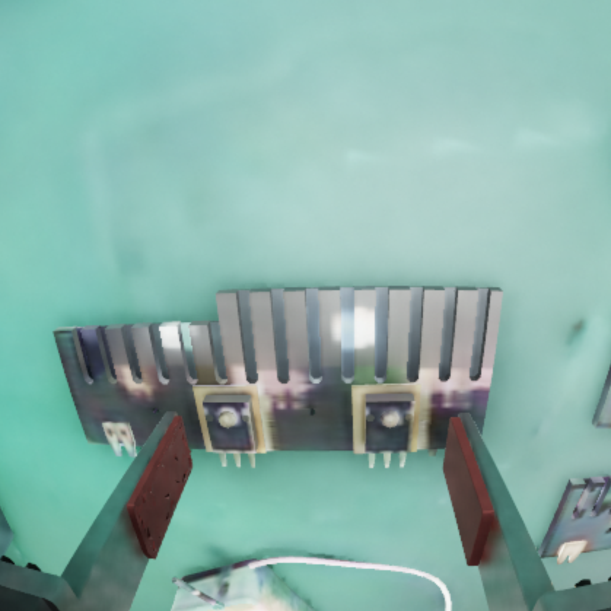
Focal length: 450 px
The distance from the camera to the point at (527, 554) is 7.6 cm.
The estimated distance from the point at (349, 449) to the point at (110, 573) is 9.3 cm.
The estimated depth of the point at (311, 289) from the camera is 13.7 cm.
